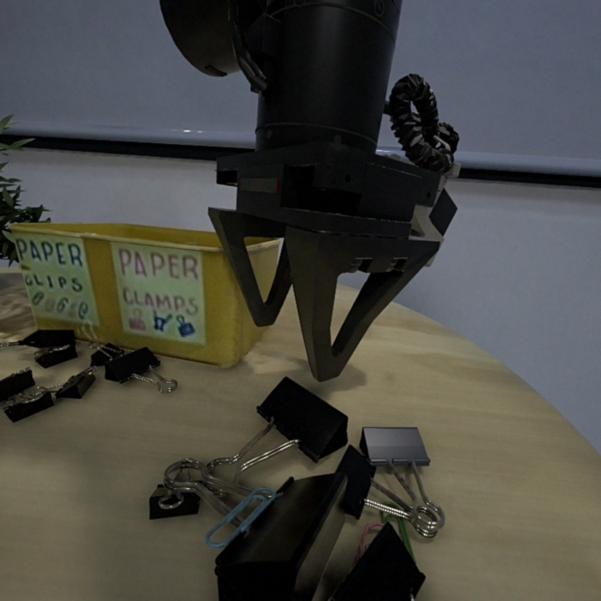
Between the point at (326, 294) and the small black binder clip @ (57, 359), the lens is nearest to the point at (326, 294).
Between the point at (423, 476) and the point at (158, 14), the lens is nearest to the point at (423, 476).
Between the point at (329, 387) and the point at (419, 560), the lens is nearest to the point at (419, 560).
